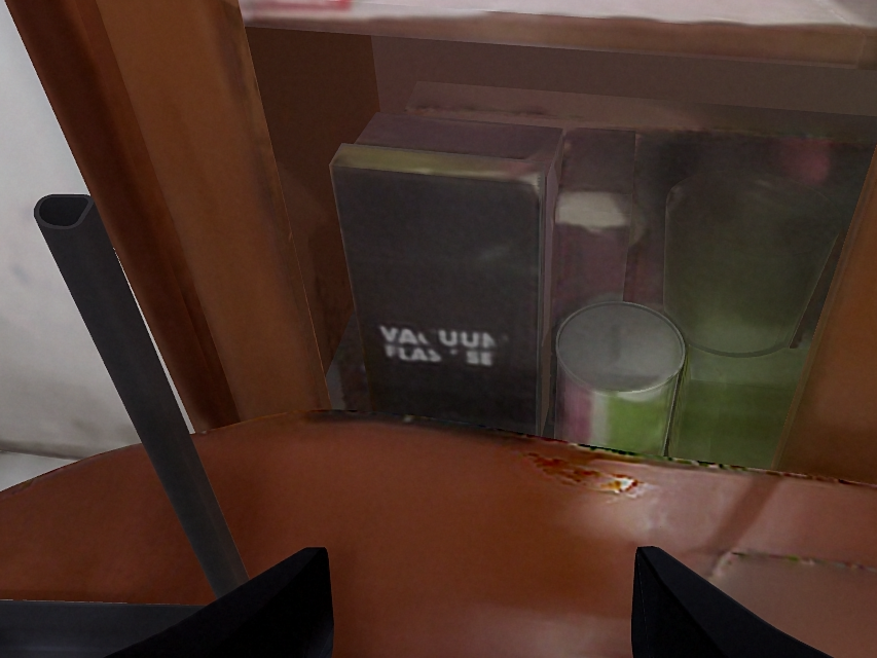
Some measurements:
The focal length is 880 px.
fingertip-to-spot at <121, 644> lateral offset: 15.9 cm left
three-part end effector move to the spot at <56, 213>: 10.6 cm left, 2.3 cm up, 11.4 cm forward
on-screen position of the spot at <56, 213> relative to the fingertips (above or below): above
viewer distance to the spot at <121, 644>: 37.2 cm
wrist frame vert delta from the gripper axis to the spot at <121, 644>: 18.3 cm down
